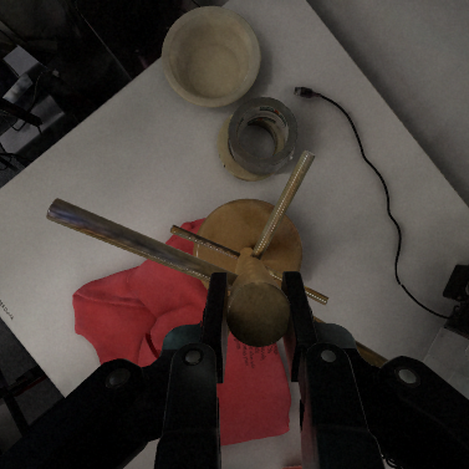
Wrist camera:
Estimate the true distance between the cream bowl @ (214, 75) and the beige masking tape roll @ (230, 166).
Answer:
166 mm
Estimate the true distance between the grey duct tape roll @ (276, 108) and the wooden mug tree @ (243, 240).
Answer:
200 mm
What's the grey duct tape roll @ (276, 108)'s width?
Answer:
I'd estimate 102 mm.
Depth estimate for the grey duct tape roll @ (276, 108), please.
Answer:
Close to 425 mm.
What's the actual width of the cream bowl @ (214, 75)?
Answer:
Maybe 158 mm.
